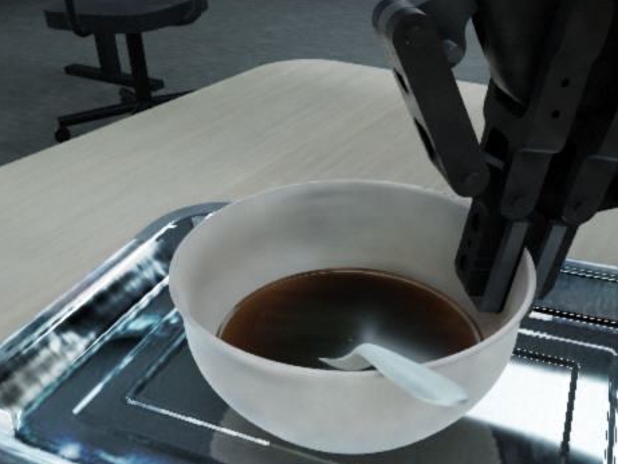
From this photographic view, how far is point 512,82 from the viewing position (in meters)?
0.192

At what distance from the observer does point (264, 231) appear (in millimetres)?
269

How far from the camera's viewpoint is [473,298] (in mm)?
237

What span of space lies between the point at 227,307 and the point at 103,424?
0.199 ft

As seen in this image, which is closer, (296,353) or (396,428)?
(396,428)

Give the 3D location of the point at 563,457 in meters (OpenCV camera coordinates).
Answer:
(0.084, 0.074, 0.218)

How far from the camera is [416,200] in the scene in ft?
0.872

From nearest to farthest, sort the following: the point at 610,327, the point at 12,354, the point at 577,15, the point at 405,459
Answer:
1. the point at 577,15
2. the point at 405,459
3. the point at 12,354
4. the point at 610,327

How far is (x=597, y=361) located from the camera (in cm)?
25.8

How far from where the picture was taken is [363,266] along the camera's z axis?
28.2 centimetres

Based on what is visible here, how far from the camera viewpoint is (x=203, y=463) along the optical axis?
222 mm

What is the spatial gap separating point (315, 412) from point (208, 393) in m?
0.080

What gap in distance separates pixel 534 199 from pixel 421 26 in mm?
67

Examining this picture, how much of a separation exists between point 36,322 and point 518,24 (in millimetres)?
209

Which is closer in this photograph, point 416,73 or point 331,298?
point 416,73

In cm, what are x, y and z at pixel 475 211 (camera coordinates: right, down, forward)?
(5.6, -0.7, 22.5)

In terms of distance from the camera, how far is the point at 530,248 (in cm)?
22.5
